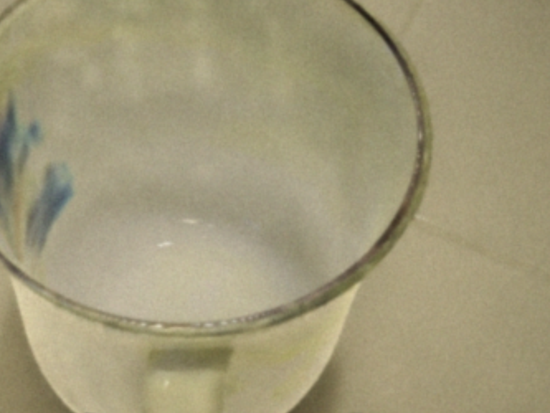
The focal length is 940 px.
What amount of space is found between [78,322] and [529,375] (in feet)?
0.491

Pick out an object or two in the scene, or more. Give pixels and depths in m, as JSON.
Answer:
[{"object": "white mug", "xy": [126, 235], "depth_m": 0.269}]

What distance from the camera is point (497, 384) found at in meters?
0.265

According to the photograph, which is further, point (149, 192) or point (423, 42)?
point (423, 42)

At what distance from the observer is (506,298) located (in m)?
0.280

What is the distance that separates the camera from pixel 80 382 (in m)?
0.200

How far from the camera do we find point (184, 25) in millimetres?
214

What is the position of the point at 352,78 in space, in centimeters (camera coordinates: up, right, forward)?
(2.7, 1.6, 20.4)

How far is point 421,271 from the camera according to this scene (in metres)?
0.282

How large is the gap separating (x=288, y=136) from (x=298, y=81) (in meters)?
0.020

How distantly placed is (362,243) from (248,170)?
0.206 ft

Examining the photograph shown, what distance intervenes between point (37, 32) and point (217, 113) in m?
0.059

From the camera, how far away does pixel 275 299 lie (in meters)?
0.264

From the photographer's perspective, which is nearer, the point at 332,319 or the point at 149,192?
the point at 332,319

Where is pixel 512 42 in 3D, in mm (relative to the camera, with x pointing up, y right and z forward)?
(56, 81, 334)

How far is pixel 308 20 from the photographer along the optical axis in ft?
0.672

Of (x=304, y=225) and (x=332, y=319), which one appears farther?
(x=304, y=225)

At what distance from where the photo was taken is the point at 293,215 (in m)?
0.259
